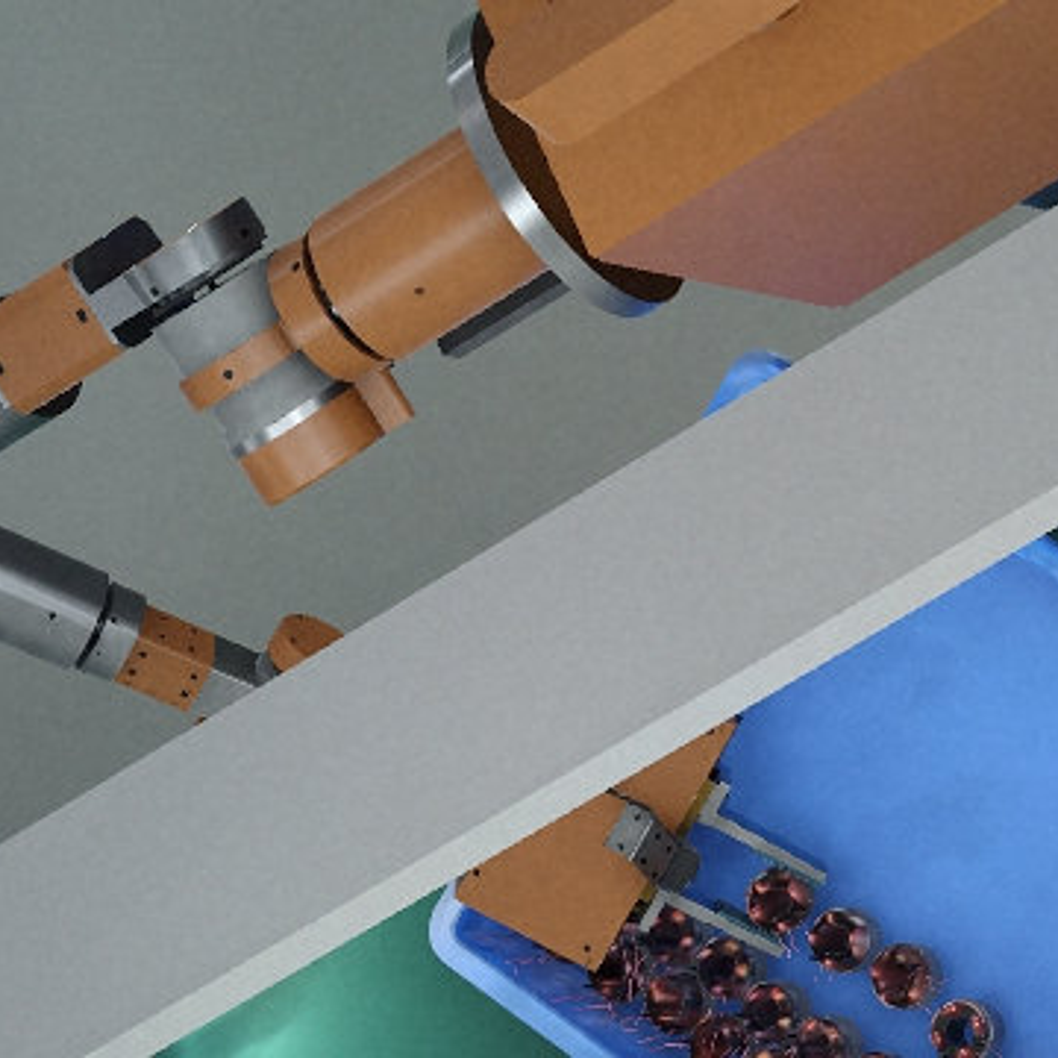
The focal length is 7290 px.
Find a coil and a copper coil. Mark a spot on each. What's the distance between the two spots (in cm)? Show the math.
Coil: pixel (765, 1018), depth ≈ 396.8 cm
Copper coil: pixel (777, 889), depth ≈ 394.9 cm
Gap in the image plane ≈ 7.2 cm
Depth gap = 396.8 - 394.9 = 1.9 cm
Total distance = sqrt(gap in the image plane^2 + depth gap^2) = sqrt(7.2^2 + 1.9^2) = 7.4 cm
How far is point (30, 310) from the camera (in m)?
3.590
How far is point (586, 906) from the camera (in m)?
3.918
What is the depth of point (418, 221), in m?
3.485
